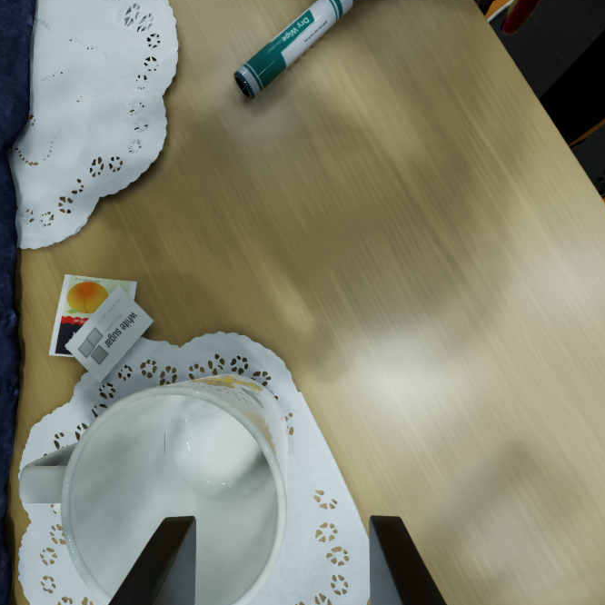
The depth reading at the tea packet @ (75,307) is 23.2 cm.
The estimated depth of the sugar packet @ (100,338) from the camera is 22.6 cm.
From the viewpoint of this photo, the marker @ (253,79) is 21.5 cm away.
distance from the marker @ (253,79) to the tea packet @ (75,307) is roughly 20.0 cm
